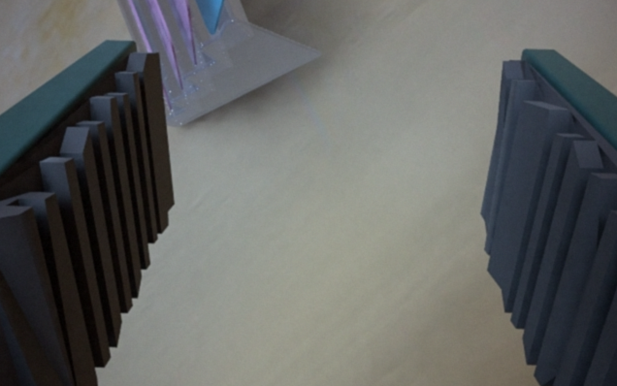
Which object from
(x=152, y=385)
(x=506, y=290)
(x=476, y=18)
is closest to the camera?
(x=506, y=290)

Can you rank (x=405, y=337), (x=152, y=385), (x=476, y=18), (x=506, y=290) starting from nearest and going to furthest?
(x=506, y=290)
(x=476, y=18)
(x=405, y=337)
(x=152, y=385)

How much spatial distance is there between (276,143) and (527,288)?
280 millimetres

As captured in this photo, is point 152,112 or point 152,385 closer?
point 152,112

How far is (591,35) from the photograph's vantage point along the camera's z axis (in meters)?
0.281

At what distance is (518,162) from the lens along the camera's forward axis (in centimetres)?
6.6

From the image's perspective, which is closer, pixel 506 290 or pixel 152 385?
pixel 506 290

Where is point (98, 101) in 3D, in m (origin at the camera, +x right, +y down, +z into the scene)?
(-0.021, -0.009, 0.059)

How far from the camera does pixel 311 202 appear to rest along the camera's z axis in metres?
0.334

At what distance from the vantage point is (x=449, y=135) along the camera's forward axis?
306 millimetres

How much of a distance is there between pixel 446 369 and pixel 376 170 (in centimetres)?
11.0

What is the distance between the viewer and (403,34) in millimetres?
309

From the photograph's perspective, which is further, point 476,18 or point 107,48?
point 476,18

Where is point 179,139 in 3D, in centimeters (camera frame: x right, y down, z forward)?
(-7.7, -3.2, 35.8)

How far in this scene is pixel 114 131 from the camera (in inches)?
2.40

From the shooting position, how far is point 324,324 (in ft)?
1.109

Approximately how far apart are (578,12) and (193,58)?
18.0cm

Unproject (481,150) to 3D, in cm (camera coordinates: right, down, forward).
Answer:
(8.6, -2.1, 30.1)

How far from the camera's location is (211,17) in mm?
245

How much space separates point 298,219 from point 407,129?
3.10 inches

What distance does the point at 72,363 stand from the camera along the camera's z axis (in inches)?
2.04

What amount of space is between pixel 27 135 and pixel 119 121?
0.46 inches

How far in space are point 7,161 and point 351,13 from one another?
28.8 cm
